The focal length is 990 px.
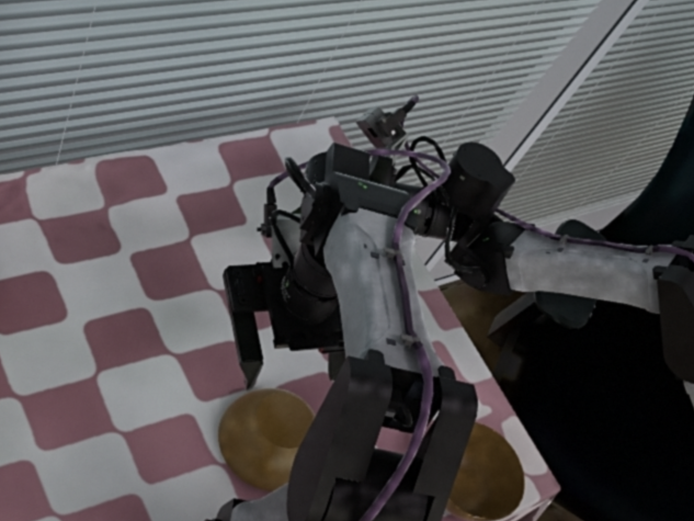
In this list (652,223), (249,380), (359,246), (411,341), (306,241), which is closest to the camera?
(411,341)

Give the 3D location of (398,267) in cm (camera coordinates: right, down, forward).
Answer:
(3.8, 0.5, 72.7)

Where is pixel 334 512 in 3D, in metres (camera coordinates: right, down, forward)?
(-0.008, 0.162, 0.635)

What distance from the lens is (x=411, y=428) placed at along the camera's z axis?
67.6 centimetres

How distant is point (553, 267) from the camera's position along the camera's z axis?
108.2cm

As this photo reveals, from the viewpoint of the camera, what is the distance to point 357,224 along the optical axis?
2.504ft

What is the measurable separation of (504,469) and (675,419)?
0.740m

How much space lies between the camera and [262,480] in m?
1.059

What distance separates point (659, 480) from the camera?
1707 millimetres

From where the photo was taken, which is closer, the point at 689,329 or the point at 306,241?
the point at 306,241

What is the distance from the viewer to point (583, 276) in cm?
106.5

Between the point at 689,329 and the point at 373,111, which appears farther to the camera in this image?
the point at 373,111

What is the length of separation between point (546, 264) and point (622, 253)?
8.2cm

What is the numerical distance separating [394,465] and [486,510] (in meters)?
0.531

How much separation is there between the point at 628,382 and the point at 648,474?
17.1 centimetres

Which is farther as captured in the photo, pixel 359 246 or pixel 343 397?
pixel 359 246

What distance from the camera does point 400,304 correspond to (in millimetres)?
702

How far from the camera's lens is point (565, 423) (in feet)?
5.564

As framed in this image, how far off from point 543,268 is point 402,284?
1.366ft

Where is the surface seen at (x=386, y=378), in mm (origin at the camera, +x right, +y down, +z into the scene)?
(25, 75, 628)

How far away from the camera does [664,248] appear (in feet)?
3.347

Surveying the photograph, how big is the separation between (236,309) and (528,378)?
34.88 inches

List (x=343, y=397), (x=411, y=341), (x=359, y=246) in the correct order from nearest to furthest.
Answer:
(x=343, y=397) < (x=411, y=341) < (x=359, y=246)
